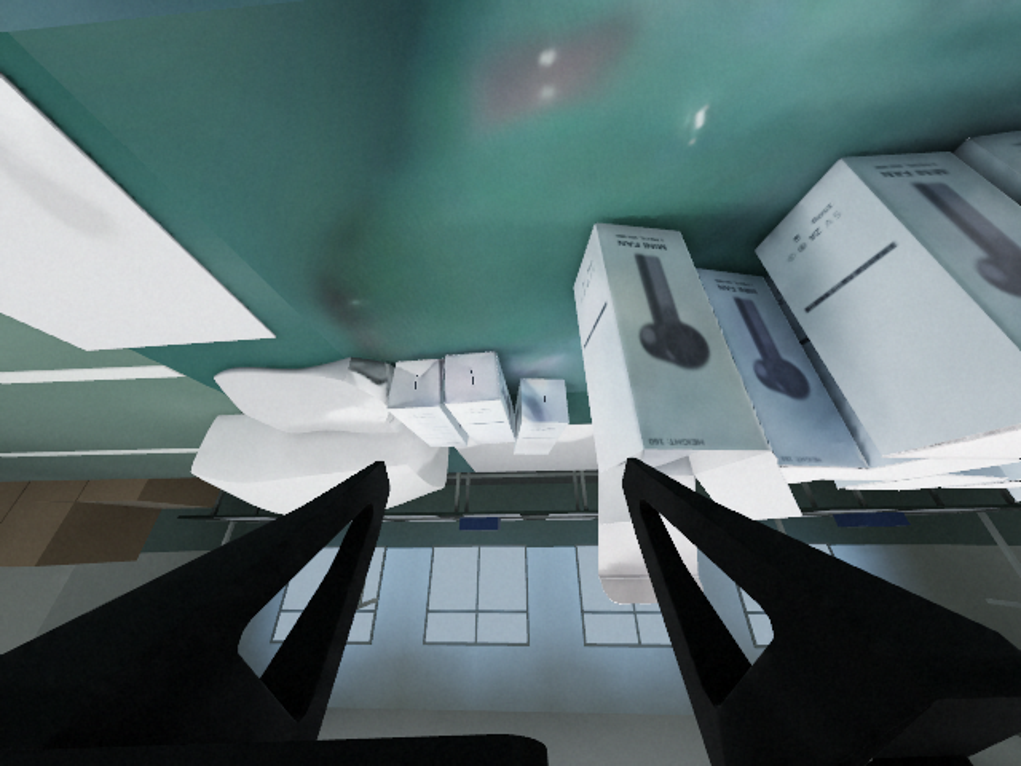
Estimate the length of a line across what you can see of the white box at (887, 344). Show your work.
Actual span: about 18.8 cm
Endpoints: (887, 155), (887, 458)
Span in the image = 458 - 155 = 303 px
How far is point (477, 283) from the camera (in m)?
0.29
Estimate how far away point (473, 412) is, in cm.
39.0
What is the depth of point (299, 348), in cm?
38.3
